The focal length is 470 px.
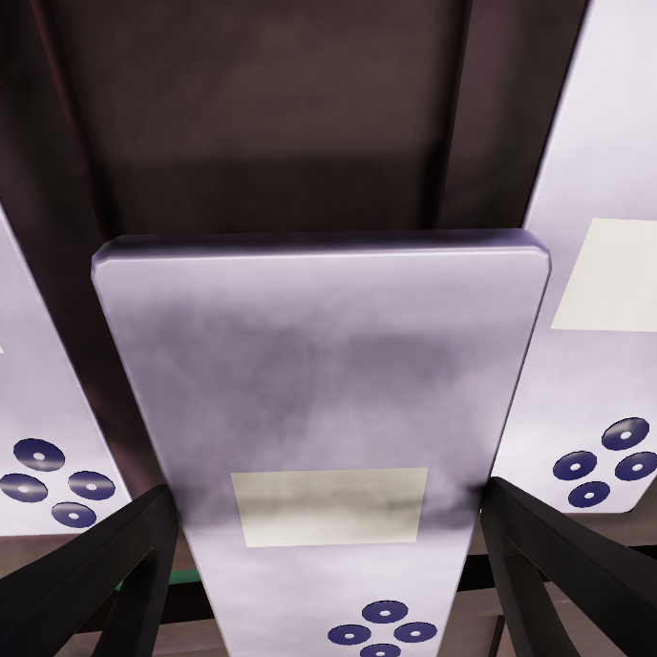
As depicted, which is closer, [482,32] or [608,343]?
[482,32]

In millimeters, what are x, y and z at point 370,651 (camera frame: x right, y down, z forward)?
(14, 113, 150)

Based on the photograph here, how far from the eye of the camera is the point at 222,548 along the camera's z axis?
11.7 centimetres

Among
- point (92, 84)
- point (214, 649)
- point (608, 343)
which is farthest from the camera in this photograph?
point (214, 649)

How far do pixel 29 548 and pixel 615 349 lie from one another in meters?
0.211

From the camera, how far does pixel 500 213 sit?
109 millimetres

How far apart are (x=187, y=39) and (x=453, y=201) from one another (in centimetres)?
6.1

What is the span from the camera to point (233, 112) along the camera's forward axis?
0.347 ft

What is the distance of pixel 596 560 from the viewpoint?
2.60 inches

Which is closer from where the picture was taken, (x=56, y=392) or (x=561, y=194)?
(x=561, y=194)

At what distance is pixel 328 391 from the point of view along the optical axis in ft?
0.295

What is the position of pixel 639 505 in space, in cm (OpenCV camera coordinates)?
(11.6, 6.7, 16.6)

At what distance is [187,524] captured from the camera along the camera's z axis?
11.1cm

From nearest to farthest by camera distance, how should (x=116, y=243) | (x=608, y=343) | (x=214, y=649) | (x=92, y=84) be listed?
(x=116, y=243), (x=92, y=84), (x=608, y=343), (x=214, y=649)

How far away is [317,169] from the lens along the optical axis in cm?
11.2

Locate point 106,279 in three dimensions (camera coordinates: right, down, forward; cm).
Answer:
(-3.5, -0.7, 7.7)

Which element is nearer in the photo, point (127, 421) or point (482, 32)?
point (482, 32)

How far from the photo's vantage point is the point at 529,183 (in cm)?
10.6

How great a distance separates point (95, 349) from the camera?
0.126 m

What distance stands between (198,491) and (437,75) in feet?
0.335

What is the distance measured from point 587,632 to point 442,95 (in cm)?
27.1

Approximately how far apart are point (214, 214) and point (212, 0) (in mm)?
39

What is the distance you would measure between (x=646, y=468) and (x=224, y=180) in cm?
16.0
